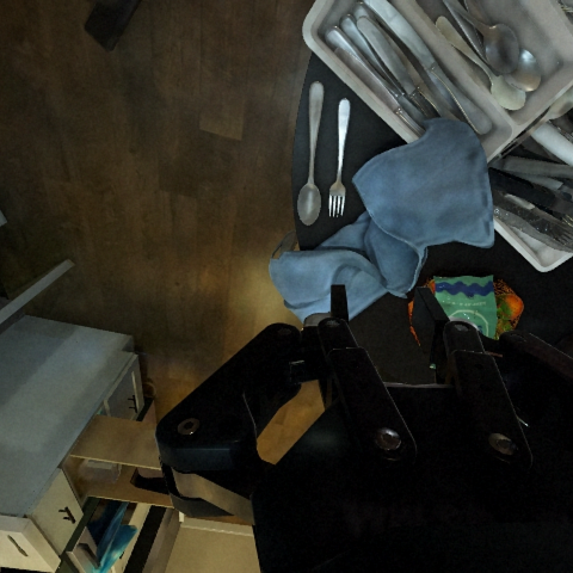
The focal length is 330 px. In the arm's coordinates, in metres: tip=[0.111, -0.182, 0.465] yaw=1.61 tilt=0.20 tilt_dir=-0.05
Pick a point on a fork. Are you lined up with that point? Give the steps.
Fork: at (343, 105)
Going straight down, the gripper lands at: (354, 142)
Error right in the image ~ -0.018 m
Error up in the image ~ 0.048 m
Image right, in the arm's axes = (cos(yaw), sin(yaw)) = (cos(1.61), sin(1.61)) = (-0.039, 0.999)
Image up, in the arm's axes = (-sin(yaw), cos(yaw)) = (-0.999, -0.039)
Move = error right * image right + error up * image up = -0.018 * (-0.039, 0.999) + 0.048 * (-0.999, -0.039) = (-0.047, -0.020) m
Goal = tip + move = (0.111, -0.182) + (-0.047, -0.020) = (0.064, -0.202) m
Length of the move = sqrt((-0.047)**2 + (-0.020)**2) = 0.051 m
Lined up (within 0.02 m)? 0.051 >= 0.02, so no
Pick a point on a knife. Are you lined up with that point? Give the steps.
Knife: at (540, 197)
Going straight down, the gripper lands at: (354, 142)
Error right in the image ~ 0.270 m
Error up in the image ~ -0.060 m
Image right, in the arm's axes = (cos(yaw), sin(yaw)) = (cos(1.61), sin(1.61)) = (-0.039, 0.999)
Image up, in the arm's axes = (-sin(yaw), cos(yaw)) = (-0.999, -0.039)
Move = error right * image right + error up * image up = 0.270 * (-0.039, 0.999) + (-0.060) * (-0.999, -0.039) = (0.049, 0.272) m
Goal = tip + move = (0.111, -0.182) + (0.049, 0.272) = (0.160, 0.090) m
Length of the move = sqrt(0.049**2 + 0.272**2) = 0.276 m
Lined up (within 0.02 m)? 0.276 >= 0.02, so no
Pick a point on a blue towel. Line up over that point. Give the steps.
Blue towel: at (419, 182)
Going straight down, the gripper lands at: (354, 142)
Error right in the image ~ 0.088 m
Error up in the image ~ -0.033 m
Image right, in the arm's axes = (cos(yaw), sin(yaw)) = (cos(1.61), sin(1.61)) = (-0.039, 0.999)
Image up, in the arm's axes = (-sin(yaw), cos(yaw)) = (-0.999, -0.039)
Move = error right * image right + error up * image up = 0.088 * (-0.039, 0.999) + (-0.033) * (-0.999, -0.039) = (0.030, 0.089) m
Goal = tip + move = (0.111, -0.182) + (0.030, 0.089) = (0.141, -0.093) m
Length of the move = sqrt(0.030**2 + 0.089**2) = 0.094 m
Lined up before the move (within 0.02 m)? 0.094 >= 0.02, so no
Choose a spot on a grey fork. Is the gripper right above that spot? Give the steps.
Grey fork: at (542, 180)
Going straight down, the gripper lands at: (354, 142)
Error right in the image ~ 0.267 m
Error up in the image ~ -0.036 m
Image right, in the arm's axes = (cos(yaw), sin(yaw)) = (cos(1.61), sin(1.61)) = (-0.039, 0.999)
Image up, in the arm's axes = (-sin(yaw), cos(yaw)) = (-0.999, -0.039)
Move = error right * image right + error up * image up = 0.267 * (-0.039, 0.999) + (-0.036) * (-0.999, -0.039) = (0.026, 0.268) m
Goal = tip + move = (0.111, -0.182) + (0.026, 0.268) = (0.137, 0.086) m
Length of the move = sqrt(0.026**2 + 0.268**2) = 0.269 m
Lined up (within 0.02 m)? 0.269 >= 0.02, so no
